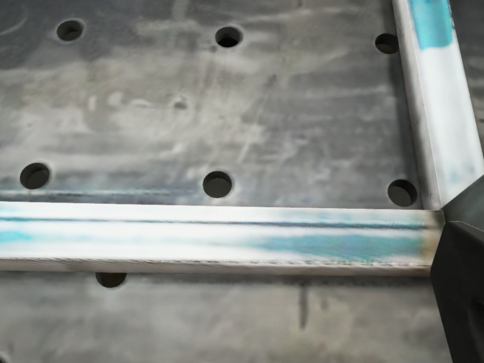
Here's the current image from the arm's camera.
Centering the tool tip on the spot at (300, 141) calls for a sideways translation of 4.1 centimetres to the right.
To be level with the spot at (300, 141), the gripper must still advance 16.0 centimetres.
From the fingertips, the distance to the spot at (327, 285) comes to 15.0 centimetres.
Measured sideways from the fingers, the position of the spot at (169, 21) is 3.8 centimetres to the left.
The spot at (169, 21) appears at a camera distance of 29.0 centimetres.
